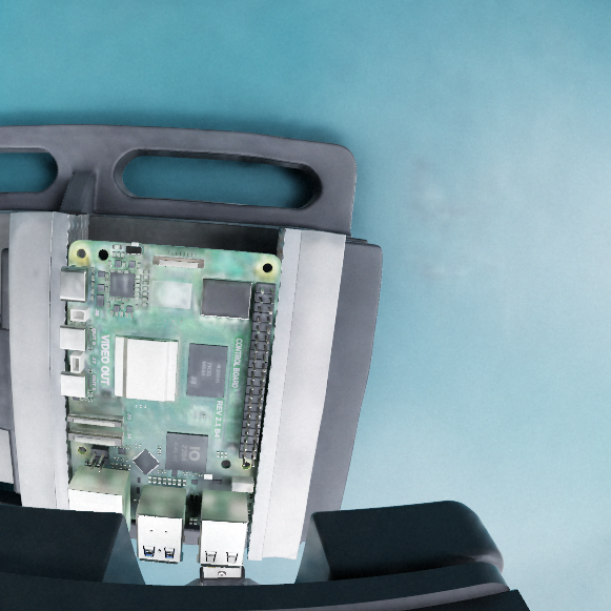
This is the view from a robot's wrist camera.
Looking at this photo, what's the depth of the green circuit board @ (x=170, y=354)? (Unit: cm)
12.8cm
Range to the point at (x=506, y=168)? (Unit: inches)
7.6in
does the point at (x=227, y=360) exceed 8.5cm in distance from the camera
yes
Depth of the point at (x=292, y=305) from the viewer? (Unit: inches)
5.2in
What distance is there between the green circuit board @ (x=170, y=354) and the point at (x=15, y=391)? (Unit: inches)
1.9in
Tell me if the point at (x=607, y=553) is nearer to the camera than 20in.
yes
